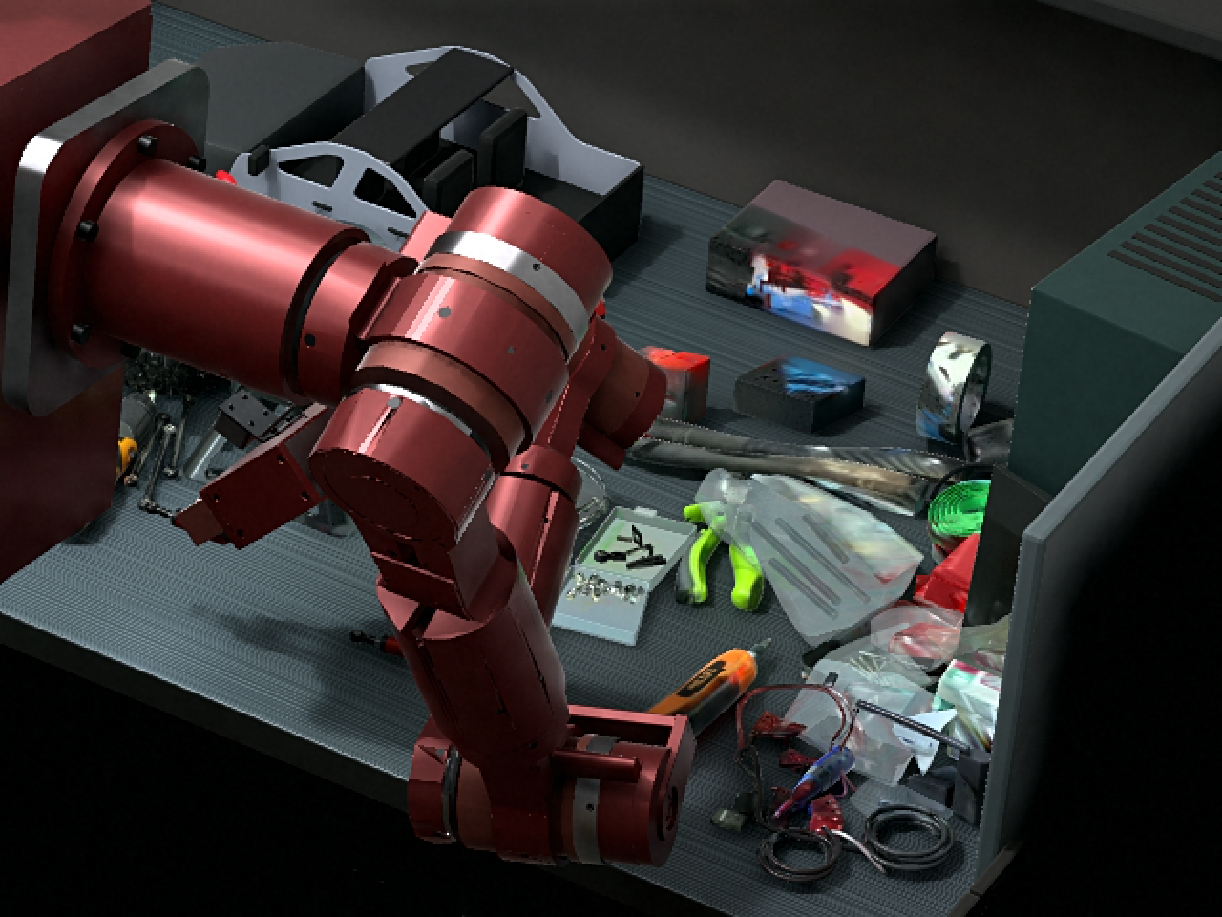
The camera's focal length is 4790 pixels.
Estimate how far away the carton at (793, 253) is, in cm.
333.0
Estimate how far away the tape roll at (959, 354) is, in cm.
316.4
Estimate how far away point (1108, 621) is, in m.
2.697
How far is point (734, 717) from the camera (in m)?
2.941
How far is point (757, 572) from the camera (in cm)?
304.4
